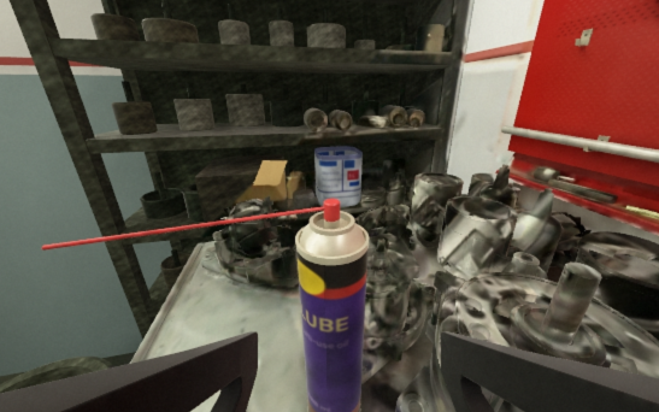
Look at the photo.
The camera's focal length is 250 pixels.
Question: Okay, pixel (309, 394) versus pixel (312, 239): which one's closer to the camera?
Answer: Pixel (312, 239)

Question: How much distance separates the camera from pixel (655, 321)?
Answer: 20.5 centimetres

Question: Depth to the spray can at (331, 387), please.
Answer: 19.1 centimetres

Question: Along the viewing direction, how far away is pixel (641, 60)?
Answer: 29.5 centimetres

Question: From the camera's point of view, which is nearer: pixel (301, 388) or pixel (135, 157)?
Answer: Pixel (301, 388)

